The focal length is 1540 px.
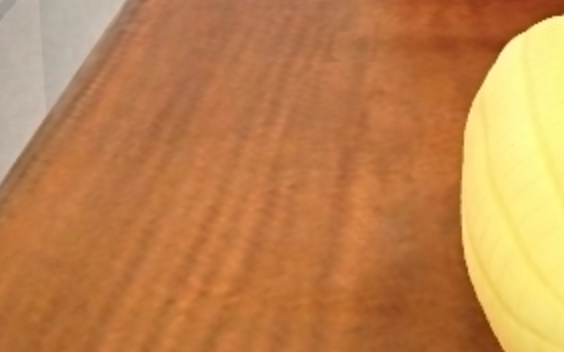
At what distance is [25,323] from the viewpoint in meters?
0.202

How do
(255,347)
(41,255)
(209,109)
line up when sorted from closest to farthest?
(255,347)
(41,255)
(209,109)

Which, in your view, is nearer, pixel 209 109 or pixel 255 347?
pixel 255 347

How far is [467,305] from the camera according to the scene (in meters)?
0.199

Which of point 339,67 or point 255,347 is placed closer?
point 255,347

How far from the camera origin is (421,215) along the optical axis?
0.227m

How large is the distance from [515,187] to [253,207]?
7.7 cm

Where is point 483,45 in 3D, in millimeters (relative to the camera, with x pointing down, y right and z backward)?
(-26, 40, -305)

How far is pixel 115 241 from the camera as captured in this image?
225 mm

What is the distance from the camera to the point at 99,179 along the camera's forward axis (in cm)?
24.8

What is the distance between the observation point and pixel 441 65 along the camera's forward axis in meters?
0.294

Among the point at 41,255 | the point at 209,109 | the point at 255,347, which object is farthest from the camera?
the point at 209,109

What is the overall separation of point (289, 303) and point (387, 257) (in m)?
0.019

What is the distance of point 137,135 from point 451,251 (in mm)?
73

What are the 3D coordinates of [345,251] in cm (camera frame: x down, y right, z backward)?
(1.1, 0.9, -21.7)

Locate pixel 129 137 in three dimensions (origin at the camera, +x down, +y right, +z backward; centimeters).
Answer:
(-0.7, -2.6, -26.5)

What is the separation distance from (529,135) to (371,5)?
0.172m

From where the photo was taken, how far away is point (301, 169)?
24.7cm

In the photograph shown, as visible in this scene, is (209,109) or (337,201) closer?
(337,201)

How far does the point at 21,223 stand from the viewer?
0.233 meters

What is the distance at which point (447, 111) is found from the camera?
0.269 m

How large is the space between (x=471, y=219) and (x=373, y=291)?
3.6 cm
